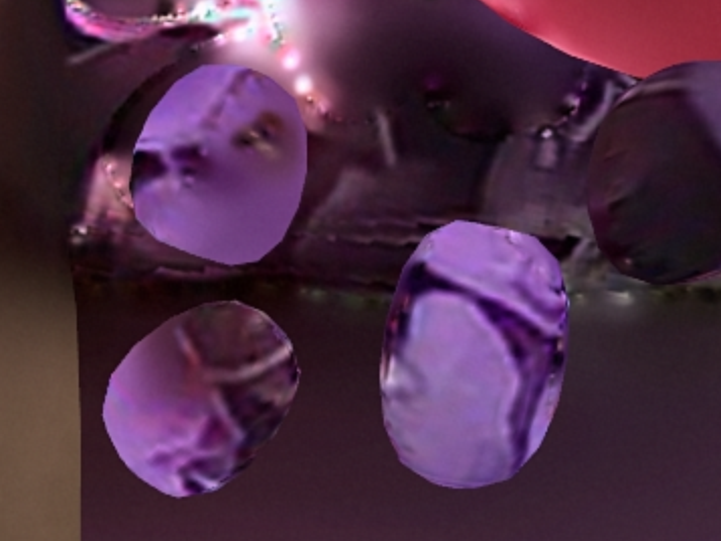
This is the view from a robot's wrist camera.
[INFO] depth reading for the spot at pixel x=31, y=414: 0.172 m
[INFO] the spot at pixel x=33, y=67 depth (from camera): 0.182 m
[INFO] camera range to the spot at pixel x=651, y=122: 0.159 m
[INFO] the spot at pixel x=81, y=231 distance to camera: 0.193 m
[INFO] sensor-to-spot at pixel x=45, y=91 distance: 0.187 m
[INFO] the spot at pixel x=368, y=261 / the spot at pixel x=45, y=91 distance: 0.078 m
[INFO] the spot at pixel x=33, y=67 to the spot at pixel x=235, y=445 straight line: 0.089 m
